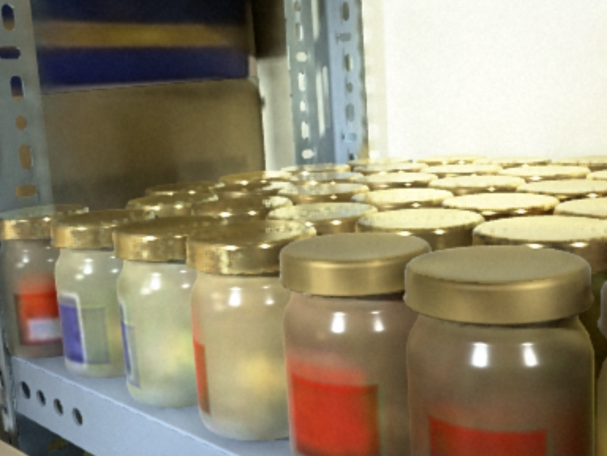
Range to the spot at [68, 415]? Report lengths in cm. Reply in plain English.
Roughly 35.2 cm from the viewpoint.

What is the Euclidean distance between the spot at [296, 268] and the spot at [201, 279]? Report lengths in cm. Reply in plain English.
About 5.7 cm.

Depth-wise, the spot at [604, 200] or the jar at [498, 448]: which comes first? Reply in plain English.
That would be the jar at [498, 448].

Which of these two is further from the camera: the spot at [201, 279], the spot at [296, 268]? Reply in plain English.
The spot at [201, 279] is the farther one.

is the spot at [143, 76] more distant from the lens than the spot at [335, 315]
Yes

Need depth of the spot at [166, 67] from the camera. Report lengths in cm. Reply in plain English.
61.4 cm or so.

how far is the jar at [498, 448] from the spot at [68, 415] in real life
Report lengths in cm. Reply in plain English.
Around 23.0 cm.

